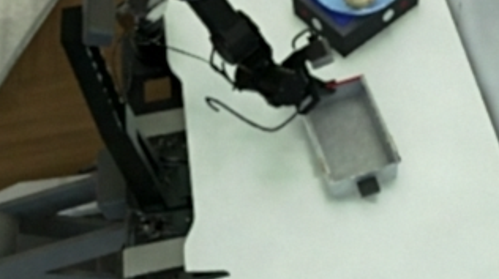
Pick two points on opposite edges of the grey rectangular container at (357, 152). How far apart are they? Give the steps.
Physical span: about 23.1 cm
Edge pixels: (330, 80), (373, 195)
Span in pixels = sqrt((373 - 330)^2 + (195 - 80)^2) = 123 px
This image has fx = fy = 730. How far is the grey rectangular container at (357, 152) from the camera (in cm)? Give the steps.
Distance from the camera = focal length * physical span / span in pixels = 730 * 23.1 / 123 = 137.1 cm
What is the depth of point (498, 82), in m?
1.351
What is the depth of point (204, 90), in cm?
145.3
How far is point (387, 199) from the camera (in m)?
1.314
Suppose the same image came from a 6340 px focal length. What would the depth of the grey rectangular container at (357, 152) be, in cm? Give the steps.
Distance from the camera = focal length * physical span / span in pixels = 6340 * 23.1 / 123 = 1190.7 cm
